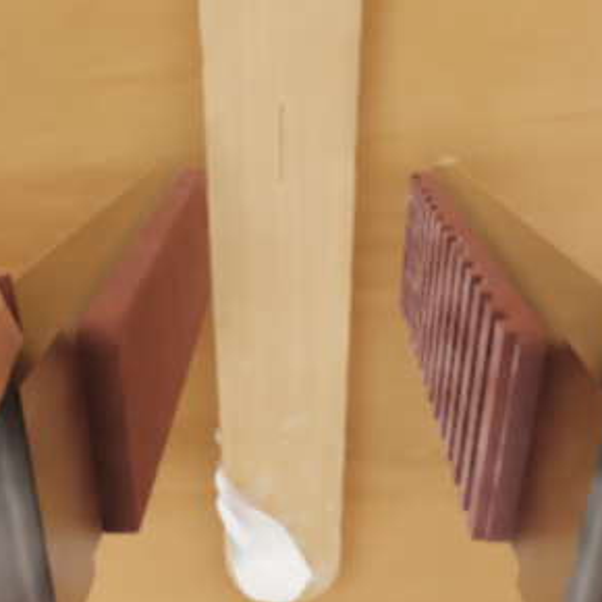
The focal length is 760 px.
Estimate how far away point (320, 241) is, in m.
0.14
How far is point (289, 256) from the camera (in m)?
0.14
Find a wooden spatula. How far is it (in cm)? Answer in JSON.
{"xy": [264, 19], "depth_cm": 12.1}
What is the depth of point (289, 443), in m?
0.16
